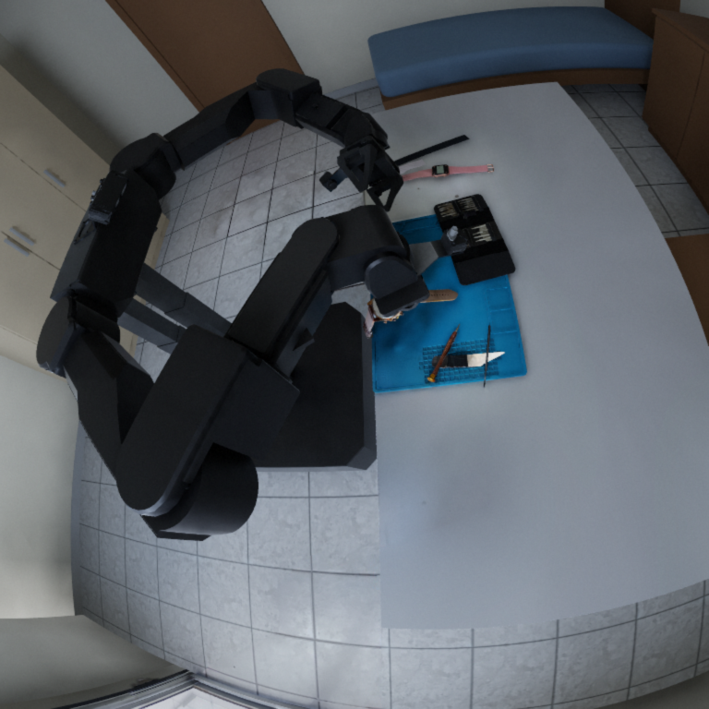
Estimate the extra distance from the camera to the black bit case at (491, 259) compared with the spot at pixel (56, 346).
The black bit case at (491, 259) is more remote from the camera than the spot at pixel (56, 346) by 20.6 centimeters.
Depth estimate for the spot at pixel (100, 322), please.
The estimated depth of the spot at pixel (100, 322) from the camera is 47.2 centimeters.
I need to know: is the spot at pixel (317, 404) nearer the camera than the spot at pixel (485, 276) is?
no
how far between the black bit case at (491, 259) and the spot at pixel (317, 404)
Between the black bit case at (491, 259) and the spot at pixel (317, 404), the distance is 82.8 centimeters.
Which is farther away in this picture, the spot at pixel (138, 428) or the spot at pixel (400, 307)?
Between the spot at pixel (138, 428) and the spot at pixel (400, 307), the one lying at greater depth is the spot at pixel (400, 307).
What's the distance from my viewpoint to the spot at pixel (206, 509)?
The camera's distance to the spot at pixel (206, 509) comes out to 26.0 centimeters.
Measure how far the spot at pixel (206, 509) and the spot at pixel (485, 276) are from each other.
A string stretched from the spot at pixel (206, 509) to the spot at pixel (485, 276) would measure 54.8 centimeters.
